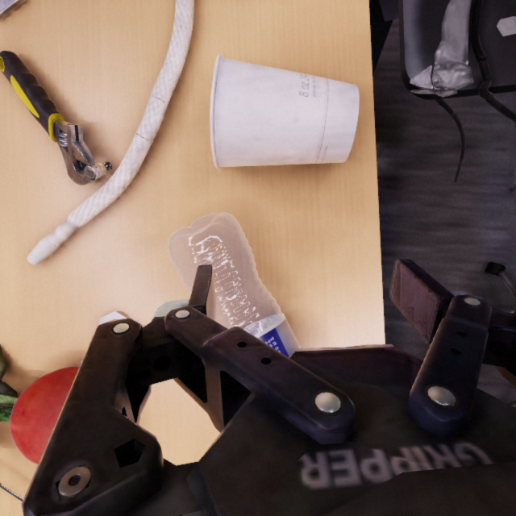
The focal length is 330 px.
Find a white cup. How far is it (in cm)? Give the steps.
Pixel: (317, 126)
Endpoints: (209, 110), (356, 127)
Size in the image = √((356 - 209)² + (127 - 110)²) = 148 px
Physical size ≈ 10.9 cm
Depth = focal length · physical size / size in the image = 330 · 10.9 / 148 = 24.3 cm
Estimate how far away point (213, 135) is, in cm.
24.7
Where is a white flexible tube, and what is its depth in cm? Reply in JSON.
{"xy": [93, 204], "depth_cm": 32.8}
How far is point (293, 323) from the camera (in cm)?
31.8
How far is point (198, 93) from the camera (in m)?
0.327
